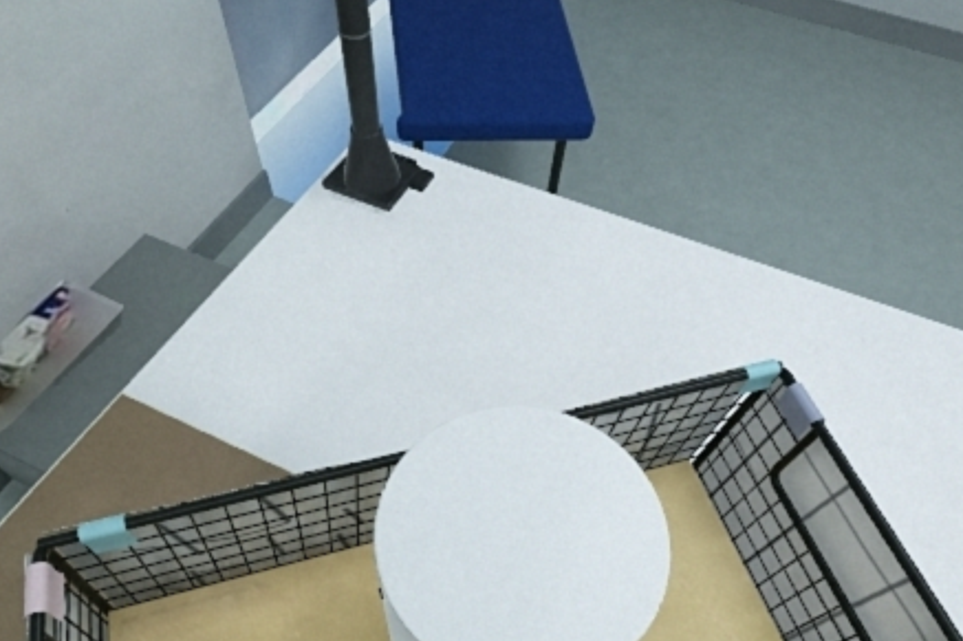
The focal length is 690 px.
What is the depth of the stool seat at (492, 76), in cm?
135.7
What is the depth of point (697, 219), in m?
1.756
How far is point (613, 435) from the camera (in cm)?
30.2
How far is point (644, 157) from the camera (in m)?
1.877
